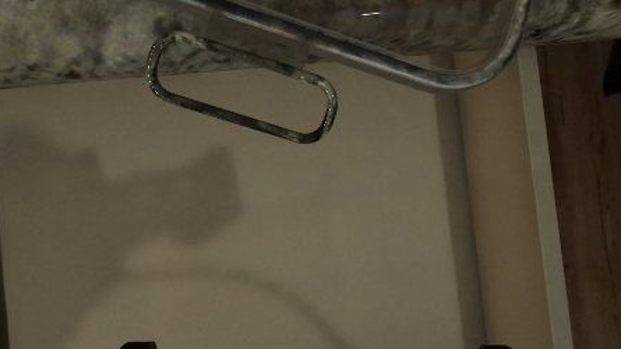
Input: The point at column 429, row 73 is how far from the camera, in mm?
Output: 157 mm, roughly.
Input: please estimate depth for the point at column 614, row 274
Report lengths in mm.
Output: Depth: 1126 mm.
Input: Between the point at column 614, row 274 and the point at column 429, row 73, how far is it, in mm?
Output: It comes to 1246 mm.
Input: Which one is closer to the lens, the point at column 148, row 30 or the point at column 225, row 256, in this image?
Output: Looks like the point at column 148, row 30.
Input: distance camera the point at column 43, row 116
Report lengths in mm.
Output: The camera is 283 mm from the point at column 43, row 116.
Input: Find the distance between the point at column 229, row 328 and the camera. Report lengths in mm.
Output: Maybe 299 mm.
